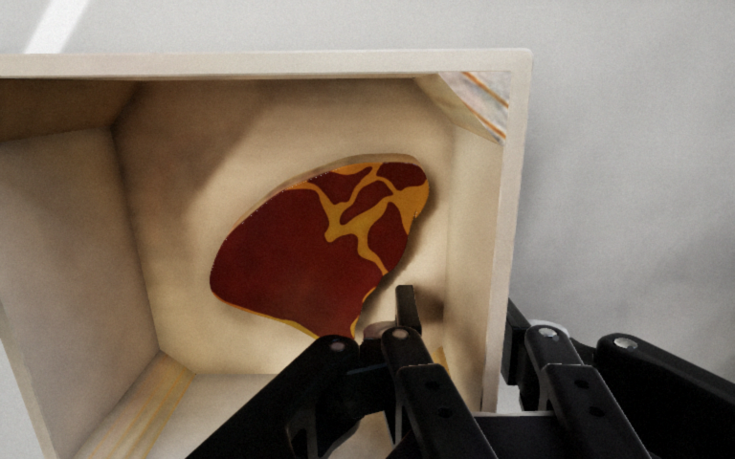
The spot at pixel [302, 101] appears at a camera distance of 14.2 centimetres.
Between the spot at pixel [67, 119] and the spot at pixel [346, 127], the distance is 8.5 centimetres.
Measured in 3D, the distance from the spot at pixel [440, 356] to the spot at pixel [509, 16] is 13.1 centimetres.
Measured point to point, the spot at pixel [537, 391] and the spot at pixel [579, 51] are 11.4 centimetres apart.
